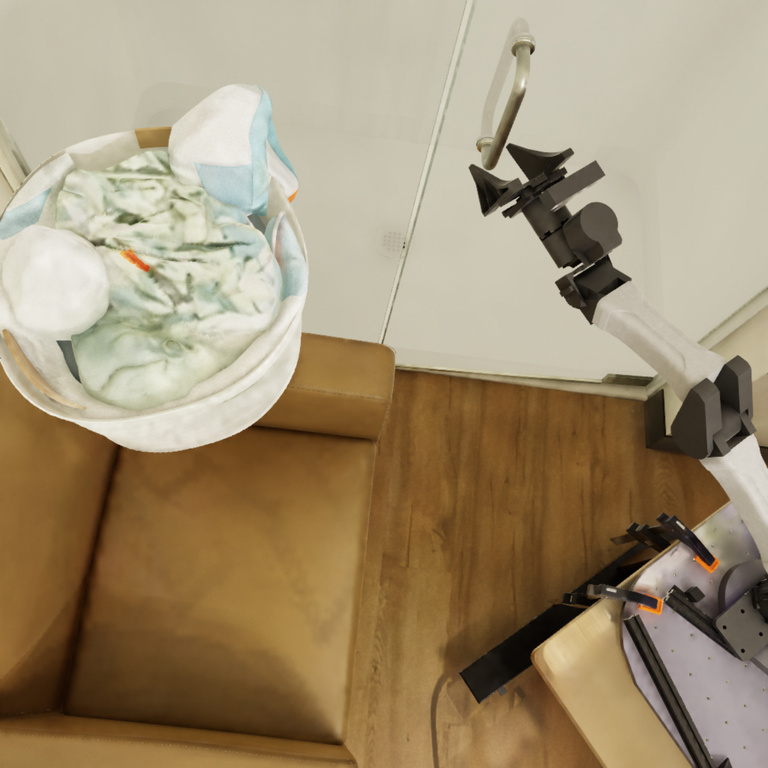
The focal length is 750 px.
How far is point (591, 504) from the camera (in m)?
2.017
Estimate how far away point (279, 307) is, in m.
0.972
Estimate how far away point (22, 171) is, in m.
1.404
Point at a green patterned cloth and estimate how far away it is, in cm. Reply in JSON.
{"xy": [196, 265], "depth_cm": 95.8}
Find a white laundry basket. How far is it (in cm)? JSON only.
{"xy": [169, 436], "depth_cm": 107.4}
